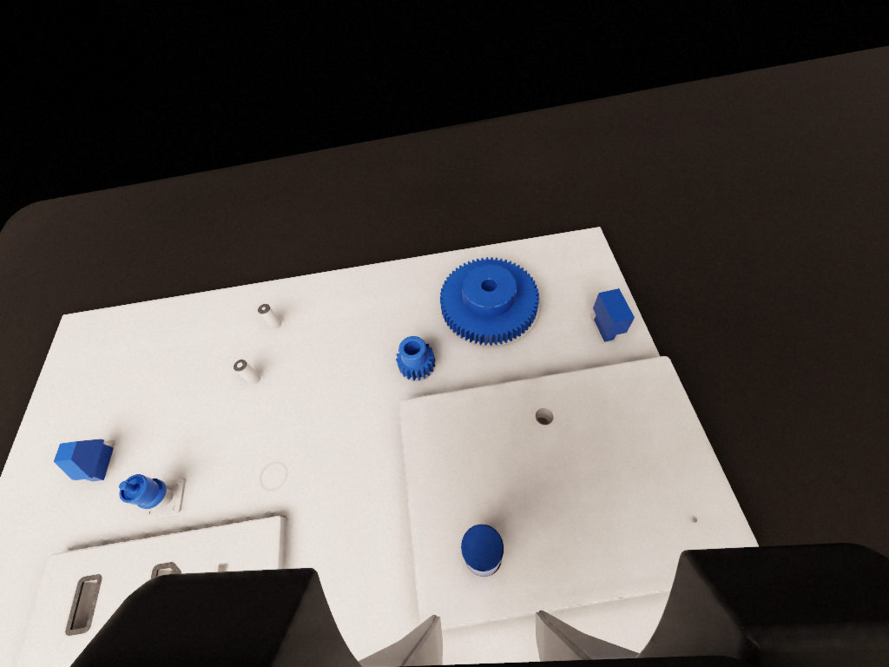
Input: The large blue disc gear near column 502, row 296: how wide? Use millimetres. Leave out the unit.
Output: 61
Input: Say which is more distant from the camera: the small blue upright block near column 76, row 458 or the blue rod near column 484, row 545.
Output: small blue upright block
Input: Jaw opening for the small blue gear near column 411, row 357? Use millimetres. Leave out the unit.
Output: 22
